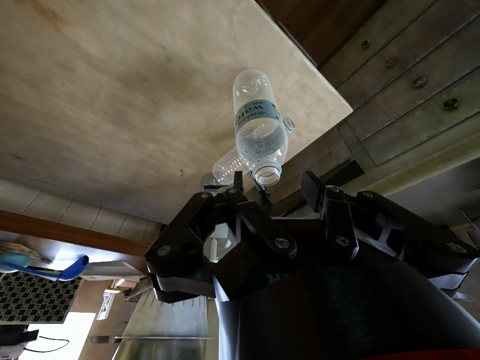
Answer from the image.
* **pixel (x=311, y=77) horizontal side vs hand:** right
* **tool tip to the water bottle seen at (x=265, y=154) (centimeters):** 3.0
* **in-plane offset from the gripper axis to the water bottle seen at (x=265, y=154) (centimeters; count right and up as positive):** -0.3, 1.6
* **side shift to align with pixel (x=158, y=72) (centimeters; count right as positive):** -15.6
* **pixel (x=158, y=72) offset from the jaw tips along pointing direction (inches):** 7.0
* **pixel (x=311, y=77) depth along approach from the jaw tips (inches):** 7.2
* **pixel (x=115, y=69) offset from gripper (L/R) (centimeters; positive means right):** -22.1
